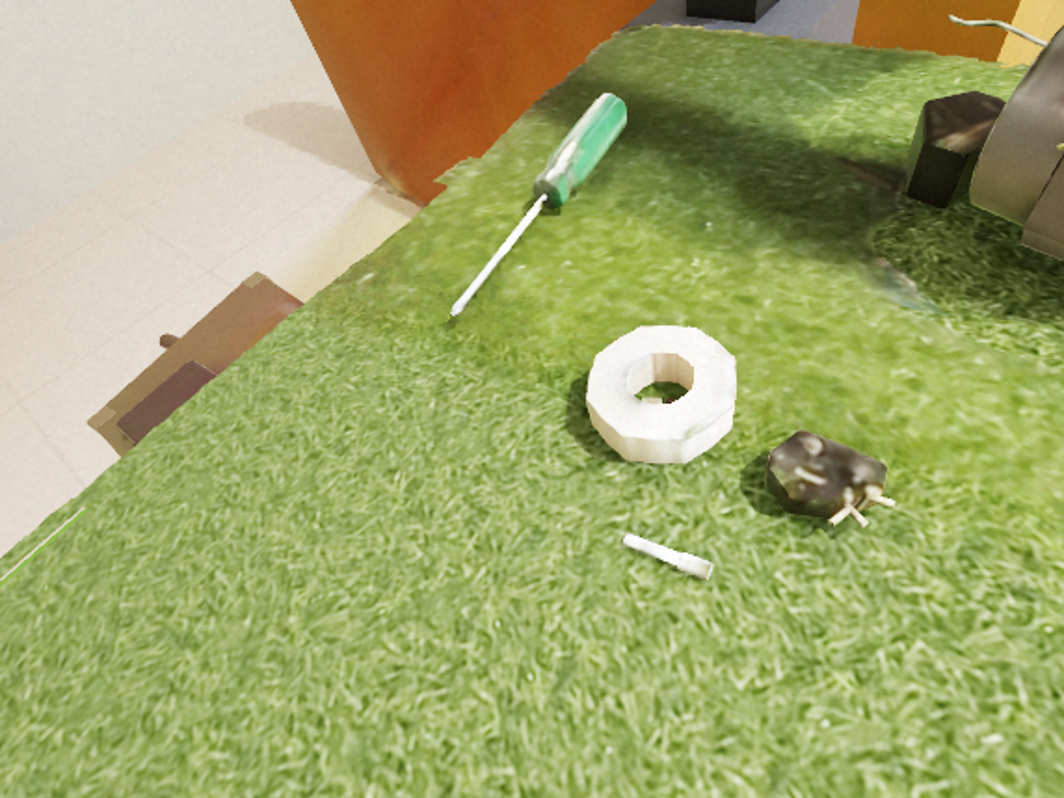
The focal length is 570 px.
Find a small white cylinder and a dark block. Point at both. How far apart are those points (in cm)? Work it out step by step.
Small white cylinder: pixel (672, 557), depth ≈ 19.1 cm
Dark block: pixel (804, 486), depth ≈ 18.7 cm
Offset in the image plane ≈ 4.9 cm
Depth offset = 19.1 - 18.7 = 0.4 cm
Distance = √(offset in the image plane² + depth offset²) = √(4.9² + 0.4²) = 4.9 cm
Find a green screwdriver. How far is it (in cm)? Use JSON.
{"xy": [609, 116], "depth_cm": 33.1}
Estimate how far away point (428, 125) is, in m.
1.367
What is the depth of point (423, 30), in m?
1.156
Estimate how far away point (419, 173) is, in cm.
154.5
